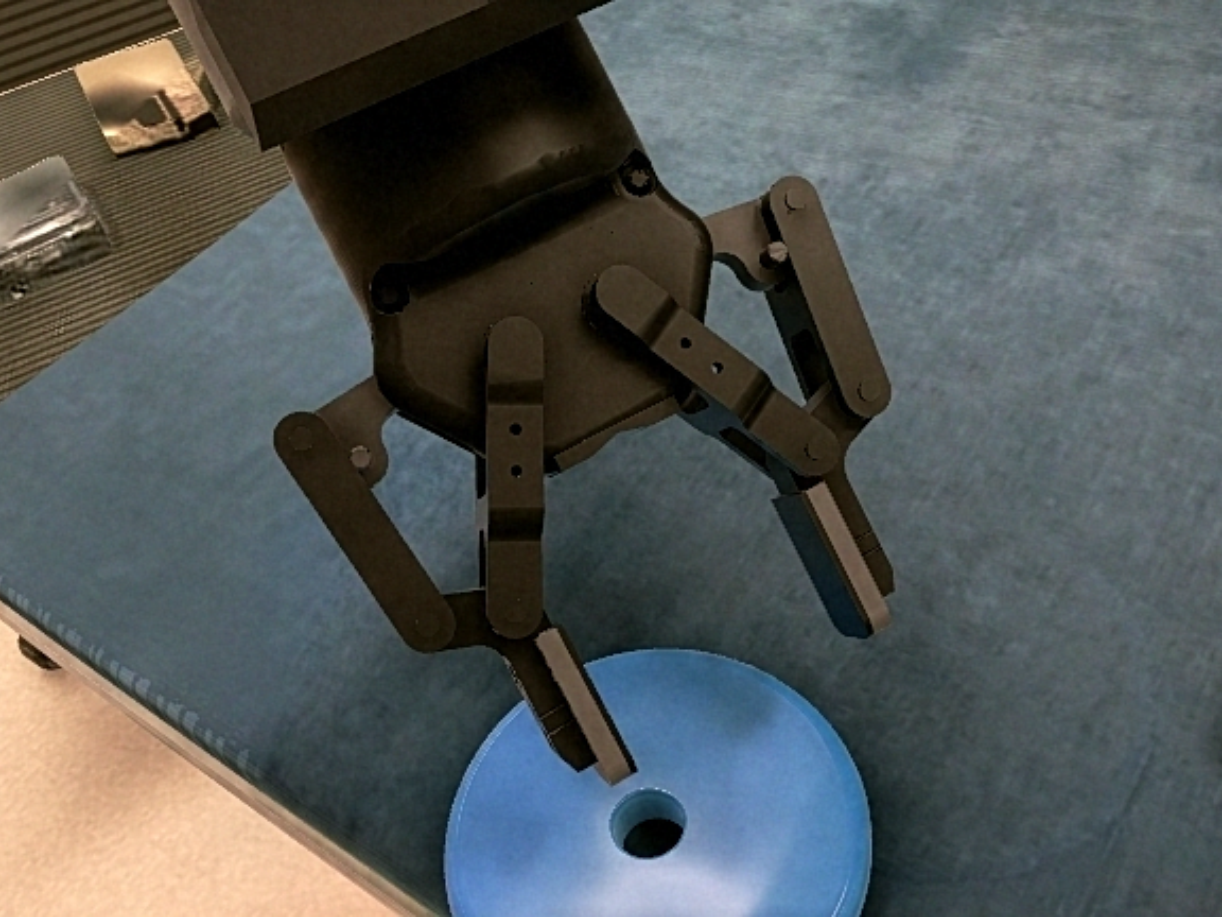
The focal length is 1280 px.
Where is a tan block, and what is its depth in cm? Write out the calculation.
Pixel: (158, 79)
Edge pixels: (94, 114), (196, 84)
Size in pixels = sqrt((196 - 94)^2 + (114 - 84)^2) = 106 px
True size ≈ 10.0 cm
Depth = focal length * true size / size in pixels = 1280 * 10.0 / 106 = 120.8 cm
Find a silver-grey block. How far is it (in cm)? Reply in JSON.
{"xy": [5, 226], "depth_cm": 108.4}
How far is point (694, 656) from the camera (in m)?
0.35
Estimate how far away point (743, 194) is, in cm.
52.1
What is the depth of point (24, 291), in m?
1.06
